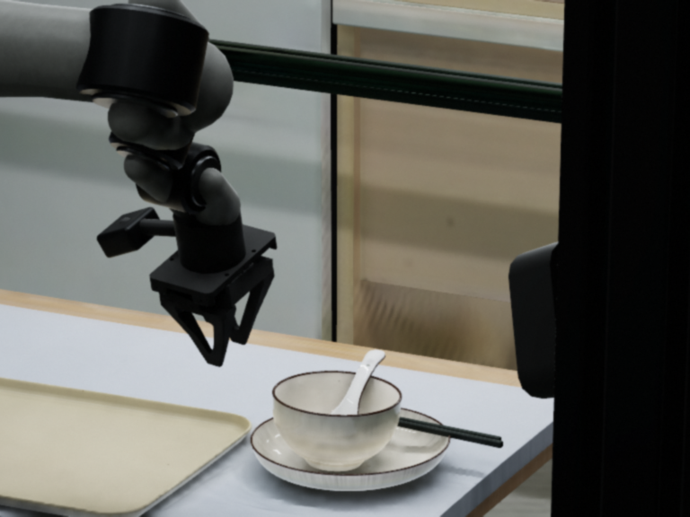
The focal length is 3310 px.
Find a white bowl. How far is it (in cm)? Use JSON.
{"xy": [313, 403], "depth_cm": 302.5}
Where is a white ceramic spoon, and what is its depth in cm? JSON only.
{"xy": [366, 369], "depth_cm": 301.9}
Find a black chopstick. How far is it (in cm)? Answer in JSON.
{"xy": [455, 435], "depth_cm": 298.3}
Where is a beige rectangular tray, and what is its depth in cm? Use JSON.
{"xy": [71, 470], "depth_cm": 298.0}
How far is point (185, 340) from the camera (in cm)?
333.2
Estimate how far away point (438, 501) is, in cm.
292.2
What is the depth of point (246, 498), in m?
2.925
